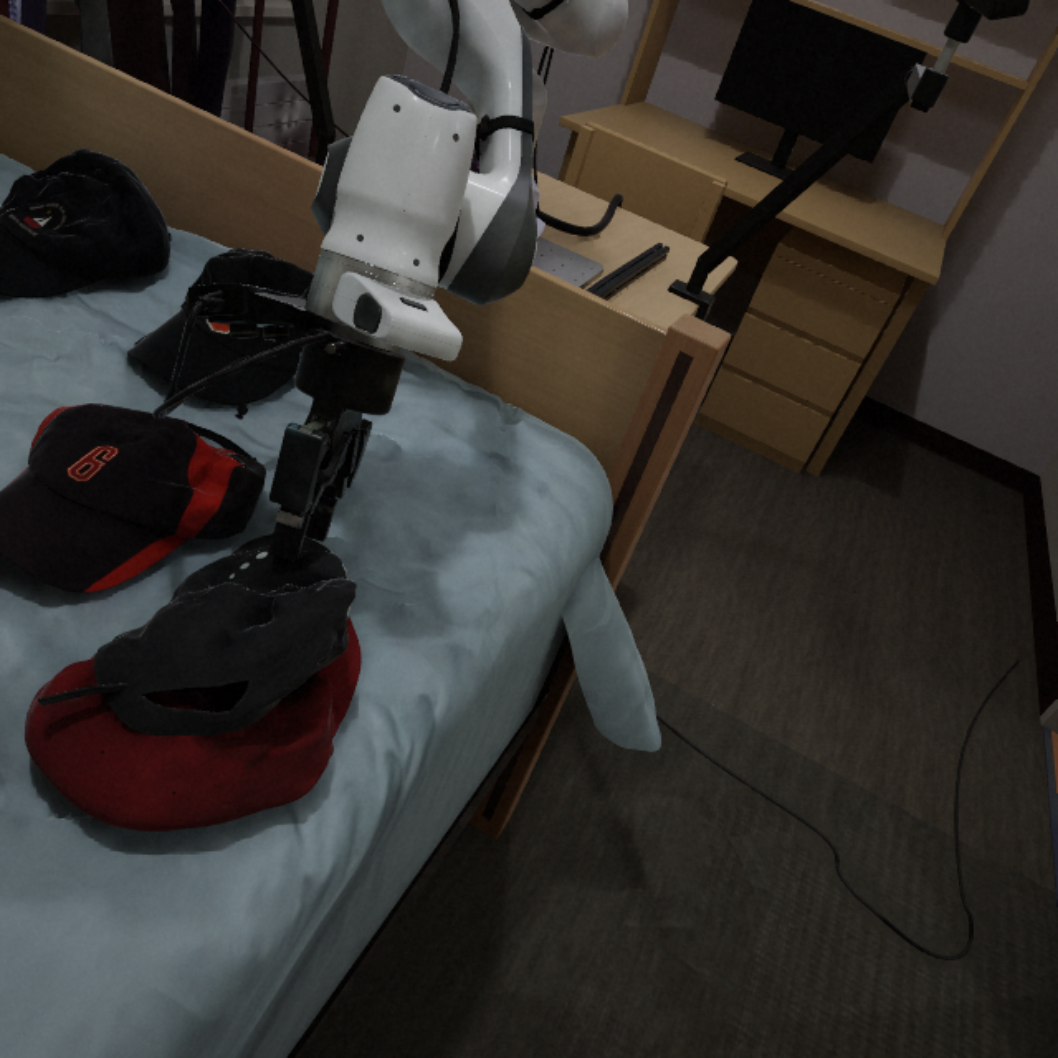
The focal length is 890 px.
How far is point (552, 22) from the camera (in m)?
1.153
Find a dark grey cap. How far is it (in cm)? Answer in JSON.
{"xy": [209, 622], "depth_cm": 58.8}
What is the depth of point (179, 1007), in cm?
53.8
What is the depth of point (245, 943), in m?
0.585
